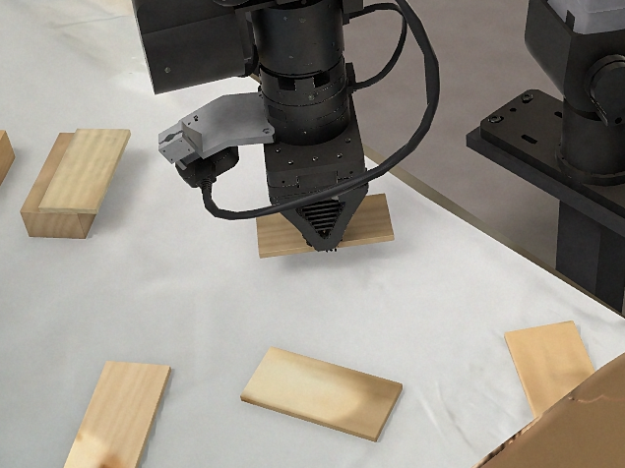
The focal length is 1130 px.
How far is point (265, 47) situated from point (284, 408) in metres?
0.235

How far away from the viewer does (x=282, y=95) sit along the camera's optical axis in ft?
2.382

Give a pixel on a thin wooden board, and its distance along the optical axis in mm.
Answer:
[367,399], 743 mm

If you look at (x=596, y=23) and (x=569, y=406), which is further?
(x=596, y=23)

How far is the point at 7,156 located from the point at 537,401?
50.3 cm

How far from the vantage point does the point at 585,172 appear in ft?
2.781

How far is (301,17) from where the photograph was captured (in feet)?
2.242

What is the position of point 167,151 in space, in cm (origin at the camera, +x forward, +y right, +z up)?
(74.4, -9.5, 5.4)

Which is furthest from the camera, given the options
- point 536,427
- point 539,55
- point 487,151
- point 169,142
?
point 487,151

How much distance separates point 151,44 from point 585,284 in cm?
44.3

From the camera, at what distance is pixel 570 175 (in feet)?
2.813

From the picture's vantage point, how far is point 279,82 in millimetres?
721

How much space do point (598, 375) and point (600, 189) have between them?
1.061 feet

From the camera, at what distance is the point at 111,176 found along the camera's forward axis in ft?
2.956

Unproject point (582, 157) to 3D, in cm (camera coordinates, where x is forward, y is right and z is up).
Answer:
(84.2, 20.1, 5.7)

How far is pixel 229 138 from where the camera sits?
75.1cm

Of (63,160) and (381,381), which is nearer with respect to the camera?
(381,381)

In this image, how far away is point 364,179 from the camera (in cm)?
67.2
